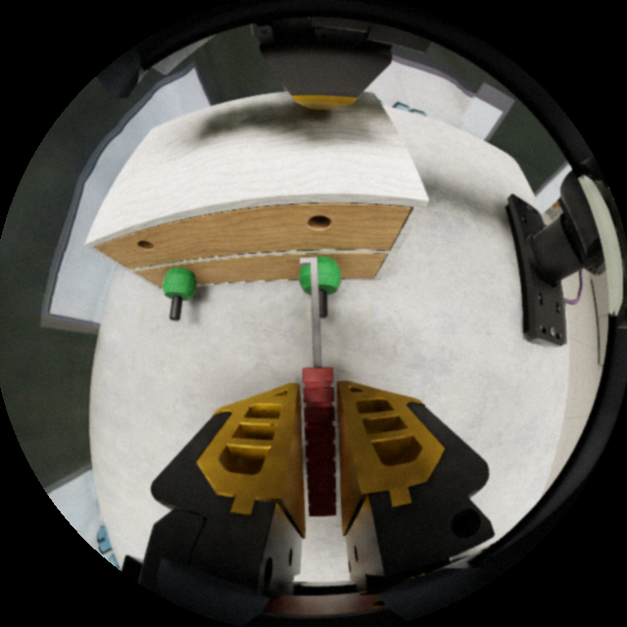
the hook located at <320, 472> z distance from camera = 7 cm
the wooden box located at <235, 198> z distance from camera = 9 cm
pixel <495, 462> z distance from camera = 13 cm
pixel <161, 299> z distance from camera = 18 cm
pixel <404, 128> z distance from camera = 24 cm
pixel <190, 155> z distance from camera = 10 cm
